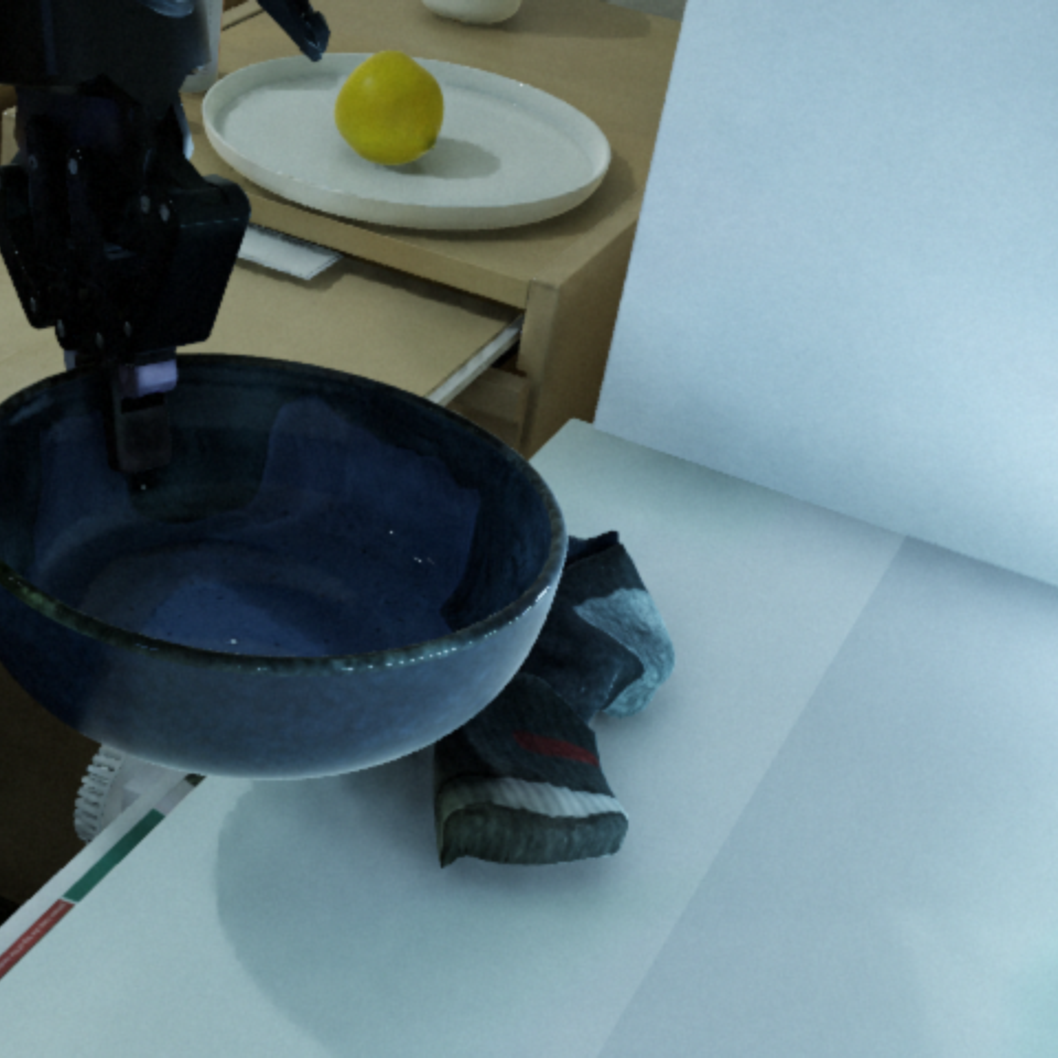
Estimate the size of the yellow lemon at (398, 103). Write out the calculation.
Physical size ≈ 6.7 cm
Edges: (353, 149), (430, 72)
Size in pixels = √((430 - 353)² + (149 - 72)²) = 109 px
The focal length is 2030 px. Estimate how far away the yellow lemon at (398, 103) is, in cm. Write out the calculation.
Distance = focal length × physical size / size in pixels = 2030 × 6.7 / 109 = 124.8 cm
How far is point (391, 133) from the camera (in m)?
1.256
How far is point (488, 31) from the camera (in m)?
1.554
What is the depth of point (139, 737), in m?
0.552
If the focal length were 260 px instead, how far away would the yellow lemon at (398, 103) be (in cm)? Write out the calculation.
Distance = focal length × physical size / size in pixels = 260 × 6.7 / 109 = 16.0 cm
